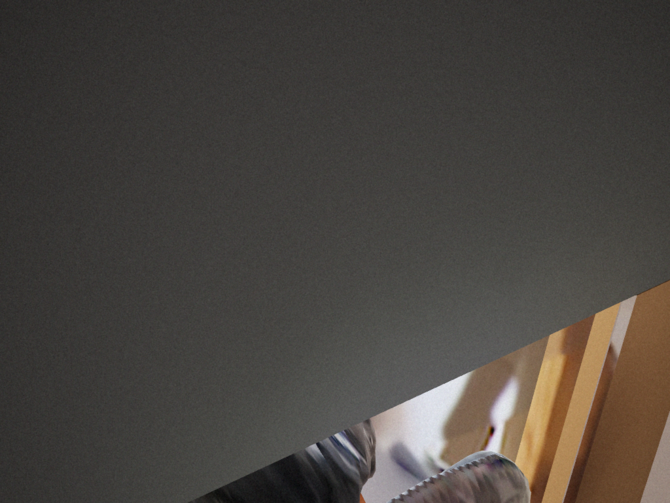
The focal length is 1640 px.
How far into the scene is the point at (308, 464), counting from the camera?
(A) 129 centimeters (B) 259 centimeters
A
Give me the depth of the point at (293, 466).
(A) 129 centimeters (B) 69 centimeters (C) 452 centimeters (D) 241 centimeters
A
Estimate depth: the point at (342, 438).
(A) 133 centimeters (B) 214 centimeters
A
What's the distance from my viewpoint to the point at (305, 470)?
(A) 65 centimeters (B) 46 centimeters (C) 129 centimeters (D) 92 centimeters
C
